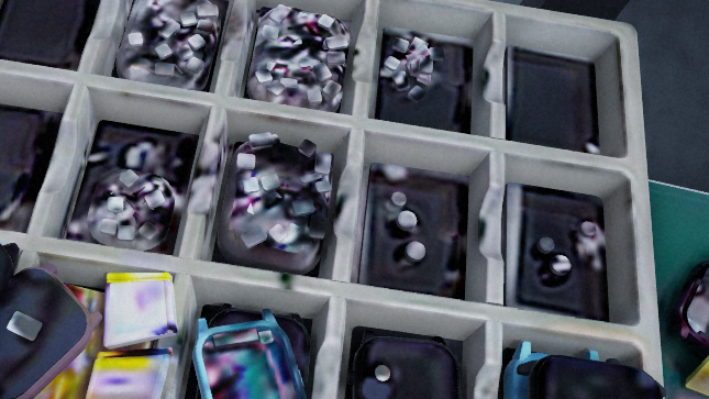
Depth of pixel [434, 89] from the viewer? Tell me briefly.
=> The range from the camera to pixel [434, 89] is 384 mm.
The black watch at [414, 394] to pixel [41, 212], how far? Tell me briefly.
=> The distance of the black watch at [414, 394] from pixel [41, 212] is about 154 mm.
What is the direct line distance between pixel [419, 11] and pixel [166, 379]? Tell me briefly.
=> Measured point to point, pixel [419, 11] and pixel [166, 379] are 202 mm apart.
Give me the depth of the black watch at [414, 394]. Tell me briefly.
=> Looking through the camera, the black watch at [414, 394] is about 310 mm away.
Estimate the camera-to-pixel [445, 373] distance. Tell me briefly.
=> Along the camera's viewing axis, pixel [445, 373] is 316 mm out.
